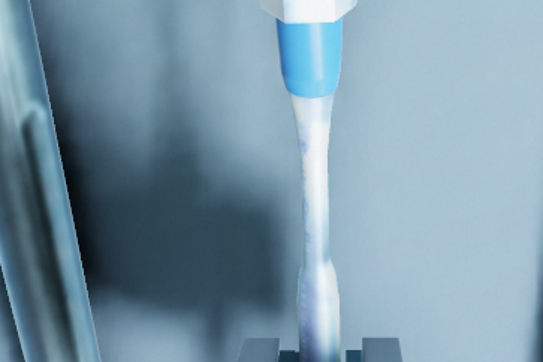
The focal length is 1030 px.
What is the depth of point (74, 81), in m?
0.138
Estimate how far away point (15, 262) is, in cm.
14.1
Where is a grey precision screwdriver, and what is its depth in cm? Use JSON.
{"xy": [47, 281], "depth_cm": 14.3}
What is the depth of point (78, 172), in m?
0.146
